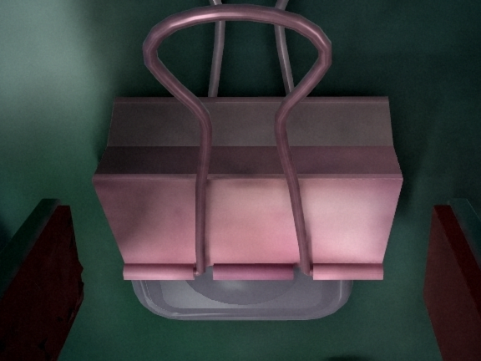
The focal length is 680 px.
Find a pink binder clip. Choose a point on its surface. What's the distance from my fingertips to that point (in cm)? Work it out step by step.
Where the fingertips would meet: pixel (255, 251), depth ~ 13.2 cm
Pink binder clip: pixel (257, 180), depth ~ 11.3 cm
Ahead = object depth - fingertip depth = 11.3 - 13.2 = -1.9 cm
Right of the fingertips ~ 0.1 cm
Down from the fingertips ~ -1.4 cm
Straight-line distance = sqrt(ahead**2 + right**2 + down**2) = sqrt((-1.9)**2 + 0.1**2 + (-1.4)**2) = 2.4 cm
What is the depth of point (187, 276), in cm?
13.6
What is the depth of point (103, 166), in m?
0.117
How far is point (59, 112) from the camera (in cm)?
13.5
